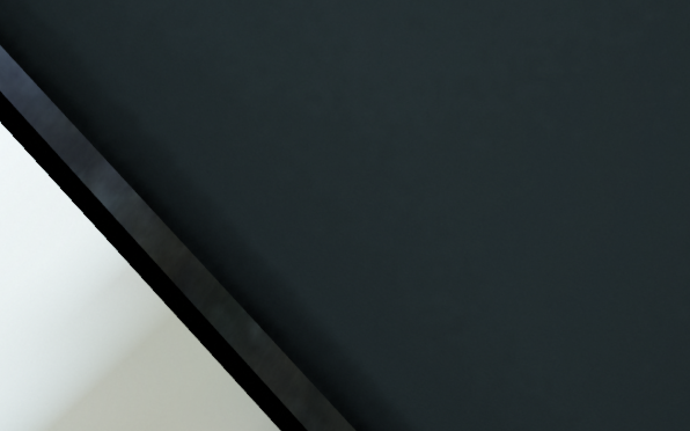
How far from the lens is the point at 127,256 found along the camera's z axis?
4036 millimetres

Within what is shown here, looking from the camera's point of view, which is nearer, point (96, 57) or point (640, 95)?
point (640, 95)

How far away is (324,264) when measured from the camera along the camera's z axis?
157.77 inches

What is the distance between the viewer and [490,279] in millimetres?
3897

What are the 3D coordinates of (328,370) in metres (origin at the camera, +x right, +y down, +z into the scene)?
(-0.031, 0.285, 4.158)

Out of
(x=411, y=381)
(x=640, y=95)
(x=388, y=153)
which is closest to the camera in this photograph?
(x=640, y=95)

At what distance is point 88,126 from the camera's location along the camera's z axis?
400.6 cm

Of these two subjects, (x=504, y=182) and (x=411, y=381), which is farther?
(x=411, y=381)

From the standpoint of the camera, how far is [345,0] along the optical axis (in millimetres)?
3654

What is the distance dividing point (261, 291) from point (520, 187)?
0.591m

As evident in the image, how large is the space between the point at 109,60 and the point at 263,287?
0.513 m

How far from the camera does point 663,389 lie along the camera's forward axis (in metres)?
3.910

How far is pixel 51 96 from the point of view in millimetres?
3994

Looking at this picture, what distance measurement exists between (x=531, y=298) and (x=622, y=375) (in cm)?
21.3

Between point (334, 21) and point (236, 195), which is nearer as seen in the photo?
point (334, 21)

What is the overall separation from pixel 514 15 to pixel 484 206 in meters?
0.390

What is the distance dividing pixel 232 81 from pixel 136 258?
1.334 feet

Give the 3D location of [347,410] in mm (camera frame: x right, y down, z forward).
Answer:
(5, 363, 4203)

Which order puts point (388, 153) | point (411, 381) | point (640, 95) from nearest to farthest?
point (640, 95)
point (388, 153)
point (411, 381)

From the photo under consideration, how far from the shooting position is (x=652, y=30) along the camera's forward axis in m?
3.489

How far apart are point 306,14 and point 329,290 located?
0.577 m

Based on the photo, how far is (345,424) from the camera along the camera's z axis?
13.820 ft

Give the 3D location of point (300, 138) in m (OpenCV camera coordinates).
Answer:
(-0.076, -0.132, 3.856)
